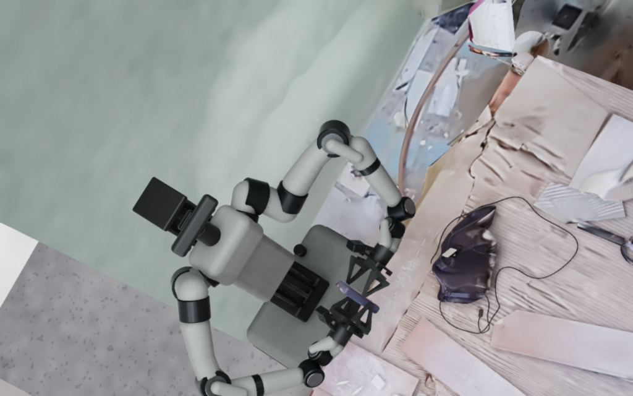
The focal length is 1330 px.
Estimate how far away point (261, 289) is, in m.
3.90
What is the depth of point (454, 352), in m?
3.75
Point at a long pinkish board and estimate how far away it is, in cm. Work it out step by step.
Position in the image: (428, 336)
Edges: (450, 387), (474, 355)
Apparent span = sqrt((474 - 450)**2 + (387 - 355)**2) = 40 px
Physical span ~ 11.2 cm
Depth = focal length * physical span / apparent span = 1330 * 11.2 / 40 = 372.4 cm
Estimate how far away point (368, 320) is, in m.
3.69
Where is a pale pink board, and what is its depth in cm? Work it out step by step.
Position in the image: (601, 343)
Edges: (560, 364), (571, 320)
Apparent span = sqrt((571 - 560)**2 + (364 - 320)**2) = 45 px
Physical span ~ 12.4 cm
Depth = focal length * physical span / apparent span = 1330 * 12.4 / 45 = 366.5 cm
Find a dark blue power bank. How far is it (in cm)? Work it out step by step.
Position in the image: (347, 291)
Edges: (337, 282), (378, 310)
Apparent span = sqrt((378 - 337)**2 + (310 - 282)**2) = 50 px
Physical span ~ 14.3 cm
Depth = focal length * physical span / apparent span = 1330 * 14.3 / 50 = 380.4 cm
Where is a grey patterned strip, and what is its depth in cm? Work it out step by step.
Position in the image: (553, 205)
Edges: (539, 197), (614, 219)
Apparent span = sqrt((614 - 539)**2 + (219 - 197)**2) = 78 px
Physical span ~ 22.7 cm
Depth = focal length * physical span / apparent span = 1330 * 22.7 / 78 = 387.1 cm
